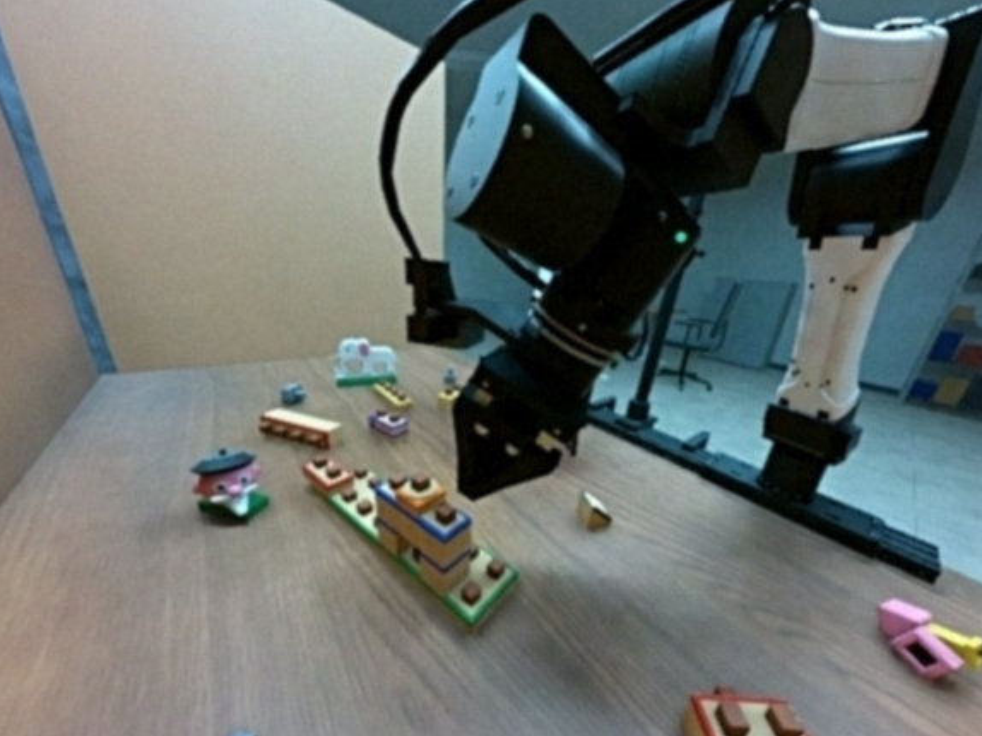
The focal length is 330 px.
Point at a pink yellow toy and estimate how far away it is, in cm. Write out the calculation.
Location: (917, 641)
Opposite edges: (915, 668), (937, 624)
Apparent size = √((937 - 915)² + (668 - 624)²) = 49 px
True size ≈ 4.3 cm
Depth = focal length × true size / apparent size = 330 × 4.3 / 49 = 29.0 cm
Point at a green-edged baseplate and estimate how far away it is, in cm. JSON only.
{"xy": [485, 586], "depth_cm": 29.3}
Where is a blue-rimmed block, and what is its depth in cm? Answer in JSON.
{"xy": [440, 533], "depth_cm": 26.1}
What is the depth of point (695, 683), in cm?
25.0
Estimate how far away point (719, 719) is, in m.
0.20
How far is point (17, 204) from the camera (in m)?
0.51
